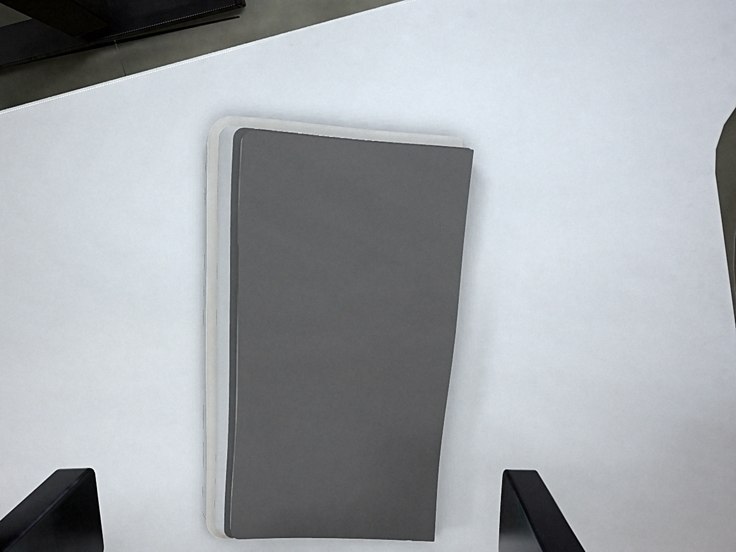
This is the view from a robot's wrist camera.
fingertip move to the dark grey rectangular slab located at column 298, row 251 (mm; use signs: + is left and down and forward) = 11, -42, 74
fingertip move to pixel column 297, row 345 (mm; positive means left and down and forward) = 13, -6, 74
fingertip move to pixel column 269, row 250 (mm; use signs: + is left and down and forward) = 22, -43, 74
